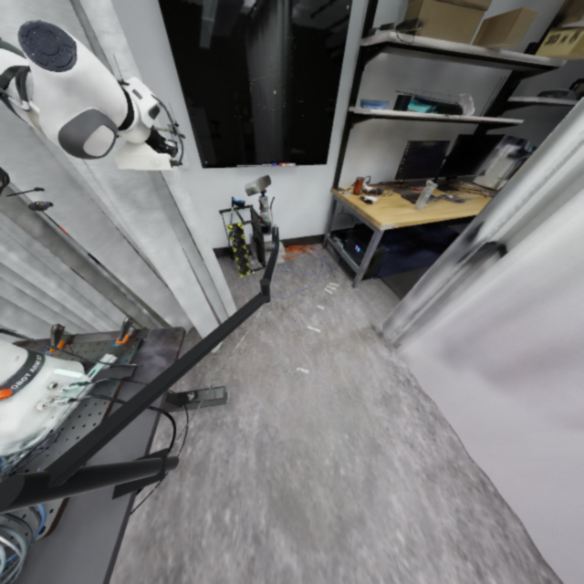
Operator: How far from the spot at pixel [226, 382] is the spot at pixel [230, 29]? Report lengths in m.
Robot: Looks like 2.33 metres.
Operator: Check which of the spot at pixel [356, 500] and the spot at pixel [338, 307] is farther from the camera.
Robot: That's the spot at pixel [338, 307].
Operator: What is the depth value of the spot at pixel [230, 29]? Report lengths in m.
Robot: Maybe 1.08 metres.
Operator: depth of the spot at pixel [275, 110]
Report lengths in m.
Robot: About 1.39 metres from the camera.
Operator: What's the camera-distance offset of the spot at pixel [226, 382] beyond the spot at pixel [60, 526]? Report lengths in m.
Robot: Estimated 0.92 metres.
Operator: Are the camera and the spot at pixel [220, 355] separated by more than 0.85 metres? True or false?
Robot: true
